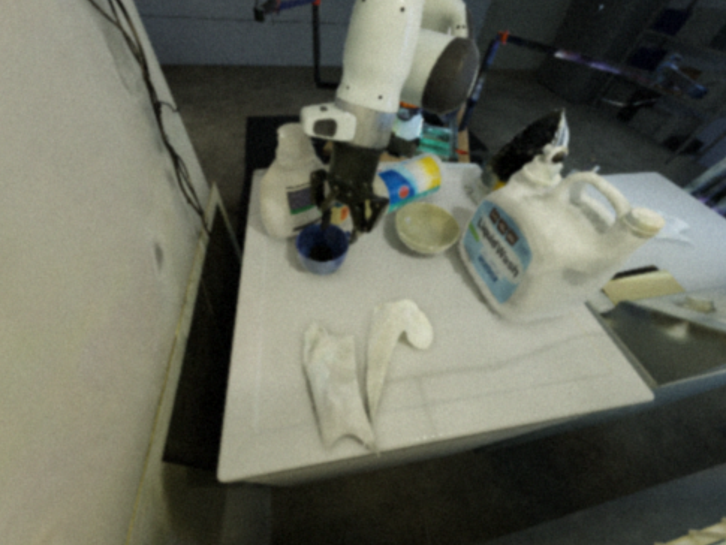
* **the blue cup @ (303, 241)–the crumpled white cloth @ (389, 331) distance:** 10 inches
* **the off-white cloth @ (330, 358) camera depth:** 18 inches
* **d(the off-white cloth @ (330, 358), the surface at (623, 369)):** 20 inches
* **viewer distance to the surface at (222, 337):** 29 inches
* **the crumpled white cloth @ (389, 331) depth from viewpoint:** 19 inches
